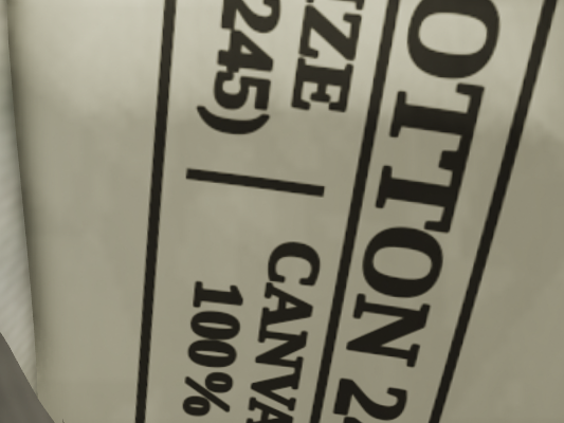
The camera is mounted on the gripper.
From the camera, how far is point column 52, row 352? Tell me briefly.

63 millimeters or so.

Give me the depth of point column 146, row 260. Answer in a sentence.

I'd say 60 millimeters.

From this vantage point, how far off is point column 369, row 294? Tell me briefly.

Roughly 61 millimeters.

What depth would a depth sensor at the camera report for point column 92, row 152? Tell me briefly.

Depth: 57 millimeters.

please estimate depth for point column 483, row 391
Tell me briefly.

About 64 millimeters from the camera.

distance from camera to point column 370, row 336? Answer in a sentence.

It's about 63 millimeters away.

